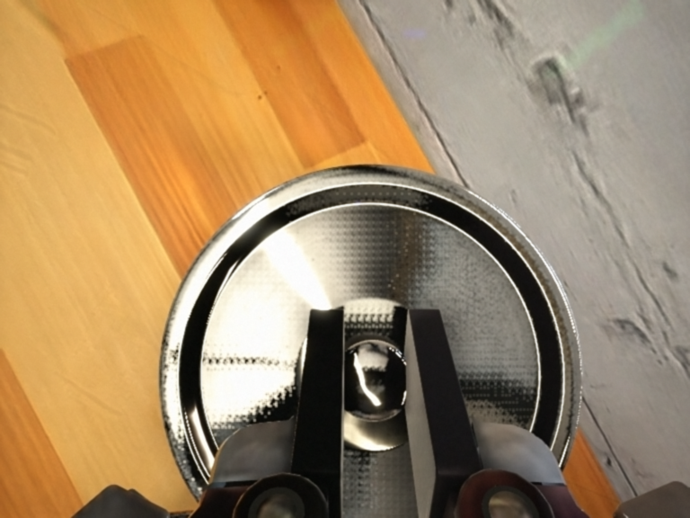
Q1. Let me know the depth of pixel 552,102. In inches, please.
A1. around 5.2 in

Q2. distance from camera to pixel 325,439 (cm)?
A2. around 6.9 cm

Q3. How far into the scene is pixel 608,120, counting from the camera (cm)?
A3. around 11.9 cm

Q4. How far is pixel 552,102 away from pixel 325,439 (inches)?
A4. around 4.4 in

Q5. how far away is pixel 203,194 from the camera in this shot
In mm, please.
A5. around 175 mm

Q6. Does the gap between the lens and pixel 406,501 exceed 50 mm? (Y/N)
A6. Y

